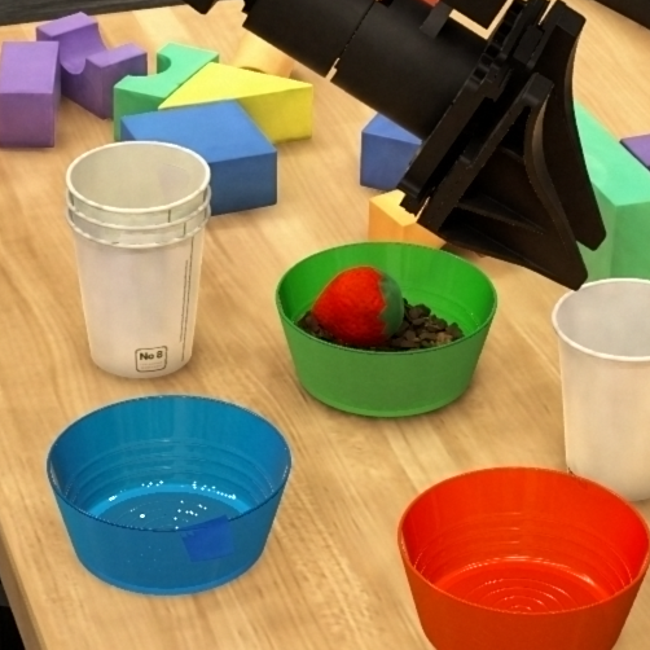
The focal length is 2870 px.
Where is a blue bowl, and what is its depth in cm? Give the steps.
Position in the image: (165, 460)
Edges: (54, 495), (282, 495)
Apparent size = 282 - 54 = 228 px
Actual size ~ 10.9 cm
Depth = focal length * actual size / apparent size = 2870 * 10.9 / 228 = 137.2 cm
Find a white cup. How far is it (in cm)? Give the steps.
Position in the image: (153, 320)
Edges: (80, 291), (199, 290)
Apparent size = sqrt((199 - 80)**2 + (291 - 290)**2) = 119 px
Actual size ~ 6.4 cm
Depth = focal length * actual size / apparent size = 2870 * 6.4 / 119 = 154.4 cm
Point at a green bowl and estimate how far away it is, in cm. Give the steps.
Position in the image: (321, 376)
Edges: (283, 329), (489, 329)
Apparent size = 489 - 283 = 206 px
Actual size ~ 10.9 cm
Depth = focal length * actual size / apparent size = 2870 * 10.9 / 206 = 151.9 cm
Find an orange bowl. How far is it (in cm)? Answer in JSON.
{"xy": [468, 532], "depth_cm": 140.1}
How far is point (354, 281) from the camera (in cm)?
155.2
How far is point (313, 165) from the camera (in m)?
1.786
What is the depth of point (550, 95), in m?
1.371
